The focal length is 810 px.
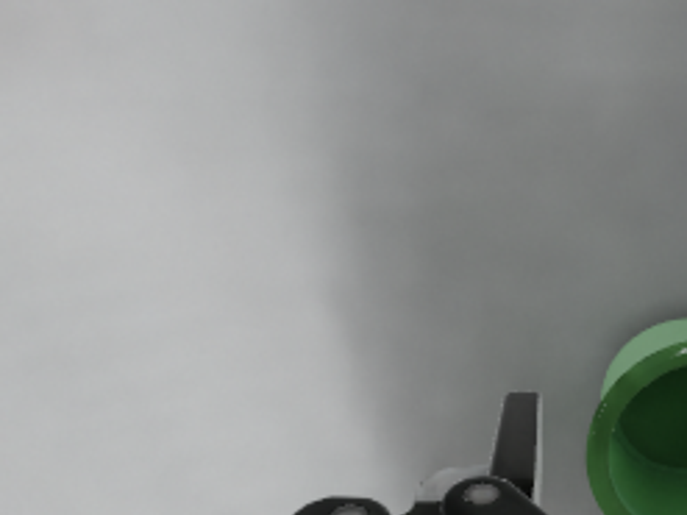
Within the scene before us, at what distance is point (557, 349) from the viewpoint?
0.661 ft

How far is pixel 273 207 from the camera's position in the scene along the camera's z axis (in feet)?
0.695

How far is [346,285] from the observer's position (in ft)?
0.695

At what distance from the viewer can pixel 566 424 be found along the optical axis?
205 mm

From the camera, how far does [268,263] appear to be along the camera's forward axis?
0.707ft

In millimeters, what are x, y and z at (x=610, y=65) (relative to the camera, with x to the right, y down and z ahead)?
(62, -45, 184)

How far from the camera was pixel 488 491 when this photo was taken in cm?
11.2

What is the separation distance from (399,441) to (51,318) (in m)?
0.095

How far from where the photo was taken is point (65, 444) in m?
0.242

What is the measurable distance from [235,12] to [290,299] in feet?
0.226

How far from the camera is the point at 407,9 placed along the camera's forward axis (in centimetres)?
19.4

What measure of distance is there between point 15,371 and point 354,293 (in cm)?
9.4

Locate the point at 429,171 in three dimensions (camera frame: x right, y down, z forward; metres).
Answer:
(0.022, -0.021, 0.200)

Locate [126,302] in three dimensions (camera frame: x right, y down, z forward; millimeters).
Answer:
(-53, 12, 227)

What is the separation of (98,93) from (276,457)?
0.332 ft

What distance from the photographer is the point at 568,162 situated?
0.191 metres
